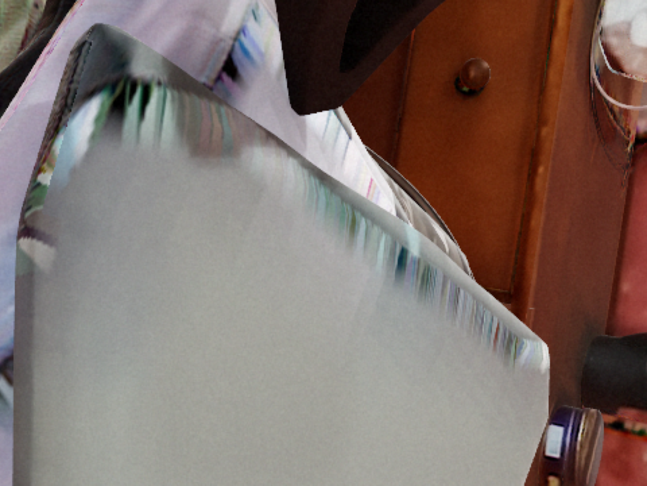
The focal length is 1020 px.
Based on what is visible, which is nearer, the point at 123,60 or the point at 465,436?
the point at 123,60

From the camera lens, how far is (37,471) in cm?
17.5

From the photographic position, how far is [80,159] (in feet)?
0.597

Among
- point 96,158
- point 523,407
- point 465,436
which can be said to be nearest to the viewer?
point 96,158

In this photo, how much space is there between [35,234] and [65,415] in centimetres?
3.2

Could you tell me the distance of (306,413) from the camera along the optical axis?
232 mm

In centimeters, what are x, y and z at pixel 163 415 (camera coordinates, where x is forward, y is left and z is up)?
(19.0, 3.0, -3.2)

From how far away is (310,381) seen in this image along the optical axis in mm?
233

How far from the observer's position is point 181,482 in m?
0.193

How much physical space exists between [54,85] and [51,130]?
0.084 feet

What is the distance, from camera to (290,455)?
22.6 centimetres

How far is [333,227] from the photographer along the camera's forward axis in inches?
9.49

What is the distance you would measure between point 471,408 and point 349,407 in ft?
0.239

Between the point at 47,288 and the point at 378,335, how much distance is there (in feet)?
0.337

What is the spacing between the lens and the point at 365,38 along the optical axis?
0.240 metres

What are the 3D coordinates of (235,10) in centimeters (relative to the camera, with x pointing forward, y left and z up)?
(23.8, 2.1, 5.4)

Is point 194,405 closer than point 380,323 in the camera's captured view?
Yes
